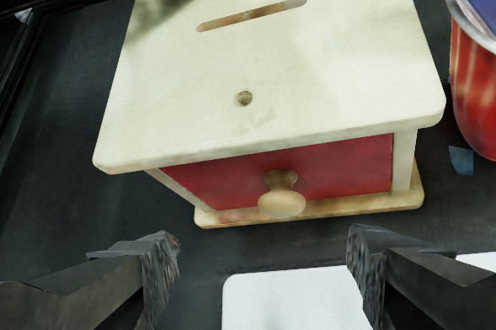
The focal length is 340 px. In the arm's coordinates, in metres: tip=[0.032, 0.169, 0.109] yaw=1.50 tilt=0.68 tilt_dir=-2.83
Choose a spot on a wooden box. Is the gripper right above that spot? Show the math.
Wooden box: at (259, 51)
Where the gripper would land: (314, 285)
Error right in the image ≈ -0.001 m
Error up in the image ≈ 0.088 m
Image right, in the arm's axes = (cos(yaw), sin(yaw)) = (cos(1.50), sin(1.50)) = (0.071, 0.997)
Image up, in the arm's axes = (-sin(yaw), cos(yaw)) = (-0.997, 0.071)
Move = error right * image right + error up * image up = -0.001 * (0.071, 0.997) + 0.088 * (-0.997, 0.071) = (-0.088, 0.005) m
Target = tip + move = (0.032, 0.169) + (-0.088, 0.005) = (-0.056, 0.174) m
Length of the move = sqrt((-0.088)^2 + 0.005^2) = 0.088 m
Lined up (within 0.02 m)? 0.088 >= 0.02, so no
